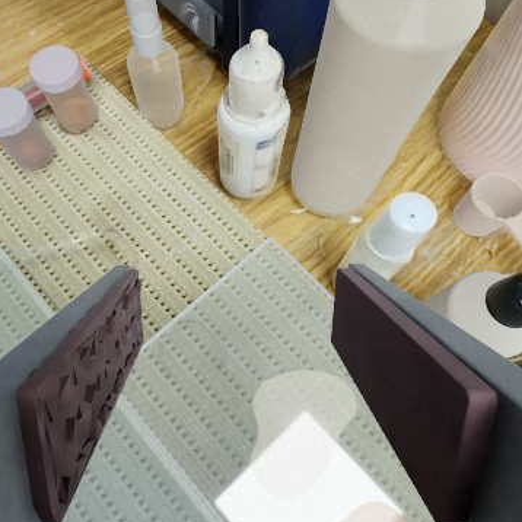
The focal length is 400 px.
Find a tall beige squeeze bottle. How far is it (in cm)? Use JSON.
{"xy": [376, 95], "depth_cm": 12.7}
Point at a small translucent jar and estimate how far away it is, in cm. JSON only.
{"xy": [0, 111], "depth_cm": 17.9}
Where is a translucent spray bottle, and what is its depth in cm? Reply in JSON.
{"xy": [158, 72], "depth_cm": 18.4}
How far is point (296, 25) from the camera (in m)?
0.17
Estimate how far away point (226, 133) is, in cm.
16.4
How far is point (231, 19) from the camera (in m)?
0.20
